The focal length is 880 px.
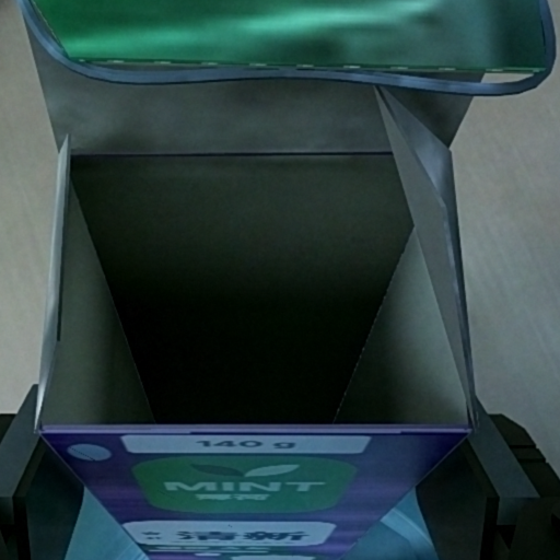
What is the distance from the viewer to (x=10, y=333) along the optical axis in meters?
0.417

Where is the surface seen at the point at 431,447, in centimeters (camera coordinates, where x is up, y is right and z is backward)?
(-2.3, 2.0, -11.8)

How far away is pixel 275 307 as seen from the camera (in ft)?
0.594

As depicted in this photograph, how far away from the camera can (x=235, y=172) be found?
13.1 cm

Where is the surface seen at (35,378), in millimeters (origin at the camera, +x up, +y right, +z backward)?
(-47, -116, -411)

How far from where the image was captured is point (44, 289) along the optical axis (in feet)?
1.373

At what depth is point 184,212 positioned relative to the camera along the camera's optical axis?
0.143 m

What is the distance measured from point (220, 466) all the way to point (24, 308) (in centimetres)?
31.2

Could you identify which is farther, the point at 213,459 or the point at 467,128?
the point at 467,128

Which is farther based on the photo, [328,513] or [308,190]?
[328,513]

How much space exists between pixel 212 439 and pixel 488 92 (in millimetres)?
54

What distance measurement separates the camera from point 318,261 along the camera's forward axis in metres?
0.161

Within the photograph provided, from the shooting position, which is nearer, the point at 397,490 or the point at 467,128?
the point at 397,490

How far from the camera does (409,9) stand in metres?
0.091

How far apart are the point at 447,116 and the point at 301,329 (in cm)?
8.3

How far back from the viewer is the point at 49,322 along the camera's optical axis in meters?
0.108

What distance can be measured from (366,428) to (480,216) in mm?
296
